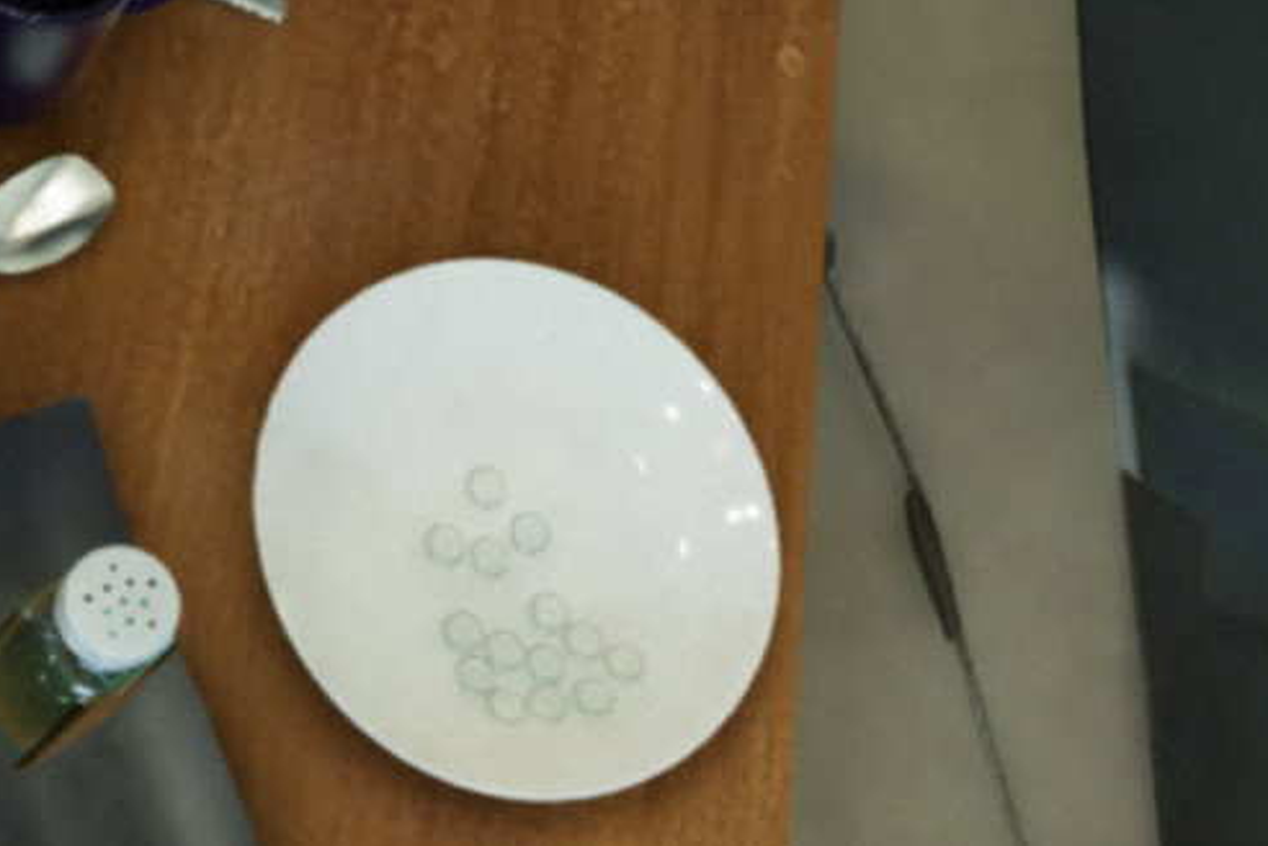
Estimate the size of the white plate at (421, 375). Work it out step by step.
Physical size: about 21.9 cm
Edge pixels: (315, 330), (716, 731)
Size in the image = sqrt((716 - 315)^2 + (731 - 330)^2) = 567 px
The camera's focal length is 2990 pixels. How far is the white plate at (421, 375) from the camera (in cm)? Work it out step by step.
Distance from the camera = focal length * physical size / size in the image = 2990 * 21.9 / 567 = 115.5 cm
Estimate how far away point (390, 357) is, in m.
1.180
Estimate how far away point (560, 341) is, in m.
1.217
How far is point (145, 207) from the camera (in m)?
1.184
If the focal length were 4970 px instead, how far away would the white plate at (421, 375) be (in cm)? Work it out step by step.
Distance from the camera = focal length * physical size / size in the image = 4970 * 21.9 / 567 = 192.0 cm
